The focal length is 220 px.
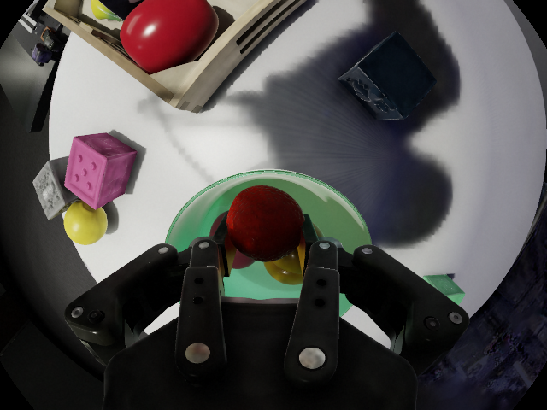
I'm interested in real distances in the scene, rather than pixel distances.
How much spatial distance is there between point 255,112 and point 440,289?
0.316m

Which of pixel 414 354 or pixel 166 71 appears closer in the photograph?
pixel 414 354

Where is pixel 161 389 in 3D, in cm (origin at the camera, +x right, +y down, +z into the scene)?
(-2.6, 4.3, 3.2)

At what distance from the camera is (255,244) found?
0.102 metres

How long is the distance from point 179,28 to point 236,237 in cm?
14.2

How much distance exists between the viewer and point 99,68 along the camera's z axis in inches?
6.21

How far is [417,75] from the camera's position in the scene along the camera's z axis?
0.410 feet

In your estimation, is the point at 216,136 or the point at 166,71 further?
the point at 216,136

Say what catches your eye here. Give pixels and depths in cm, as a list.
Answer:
- pink block (97, 184): 15.2 cm
- yellow fruit (85, 217): 17.1 cm
- dark block (391, 86): 12.9 cm
- round fruit (250, 219): 10.5 cm

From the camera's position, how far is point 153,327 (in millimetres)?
280

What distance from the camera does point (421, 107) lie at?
0.584ft

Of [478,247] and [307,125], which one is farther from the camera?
[478,247]

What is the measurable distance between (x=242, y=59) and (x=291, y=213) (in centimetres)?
15.1

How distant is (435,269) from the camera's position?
0.246m

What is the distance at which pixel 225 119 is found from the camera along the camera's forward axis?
0.186m

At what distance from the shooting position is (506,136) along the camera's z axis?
17.9cm

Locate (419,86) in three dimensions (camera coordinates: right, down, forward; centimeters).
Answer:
(11.7, -9.5, 12.8)

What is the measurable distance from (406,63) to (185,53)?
0.553 ft
